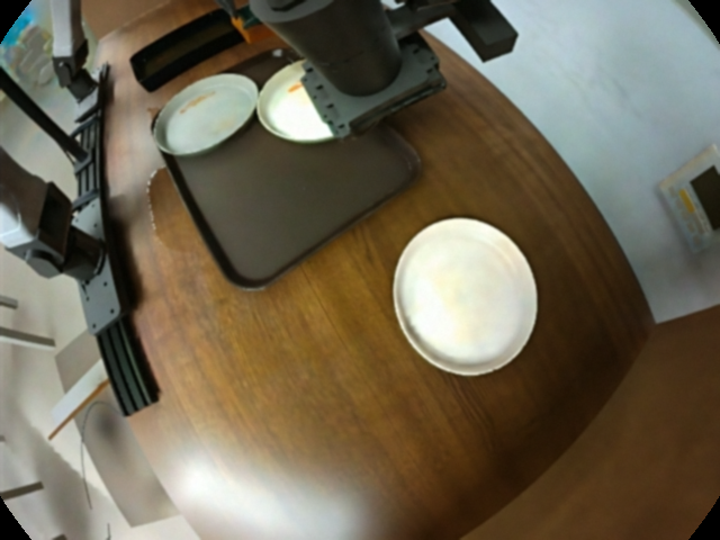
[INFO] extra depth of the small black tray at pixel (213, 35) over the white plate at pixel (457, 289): 133mm
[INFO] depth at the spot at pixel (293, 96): 401mm
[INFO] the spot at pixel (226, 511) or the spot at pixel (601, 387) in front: The spot at pixel (226, 511)
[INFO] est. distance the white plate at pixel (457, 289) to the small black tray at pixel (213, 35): 747mm
